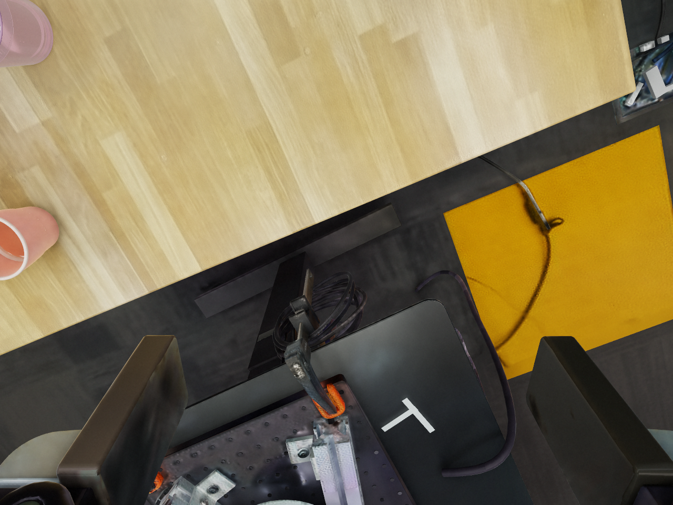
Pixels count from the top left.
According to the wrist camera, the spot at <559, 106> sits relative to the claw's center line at 2.0 cm up.
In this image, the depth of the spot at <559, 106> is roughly 42.6 cm.
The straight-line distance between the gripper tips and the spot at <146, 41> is 39.5 cm.
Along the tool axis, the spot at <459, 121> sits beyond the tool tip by 34.5 cm.
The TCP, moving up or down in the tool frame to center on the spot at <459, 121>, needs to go 0.6 cm up.
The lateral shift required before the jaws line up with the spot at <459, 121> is 11.6 cm right.
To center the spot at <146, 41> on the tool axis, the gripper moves 17.8 cm left and 7.7 cm up.
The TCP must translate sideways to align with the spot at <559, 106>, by 21.3 cm right.
